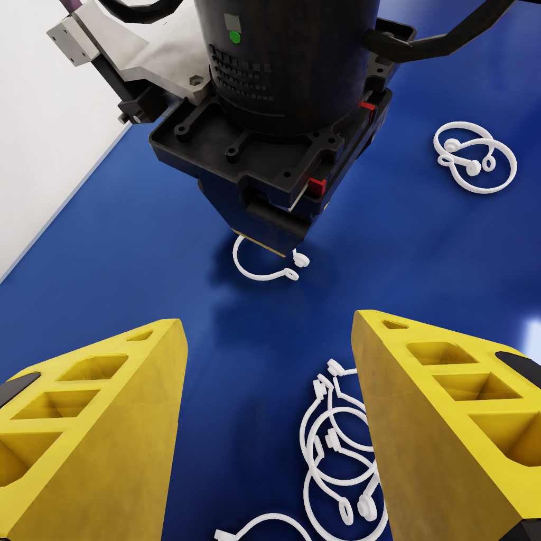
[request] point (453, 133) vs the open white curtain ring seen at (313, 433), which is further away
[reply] Point (453, 133).
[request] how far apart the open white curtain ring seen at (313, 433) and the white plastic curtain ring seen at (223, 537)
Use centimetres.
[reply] 6.8 centimetres.
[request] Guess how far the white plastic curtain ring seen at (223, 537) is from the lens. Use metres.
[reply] 0.170 metres.
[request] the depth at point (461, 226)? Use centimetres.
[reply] 24.7 centimetres.
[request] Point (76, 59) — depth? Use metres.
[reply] 0.145 metres.
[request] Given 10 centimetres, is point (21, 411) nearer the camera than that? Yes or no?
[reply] Yes.
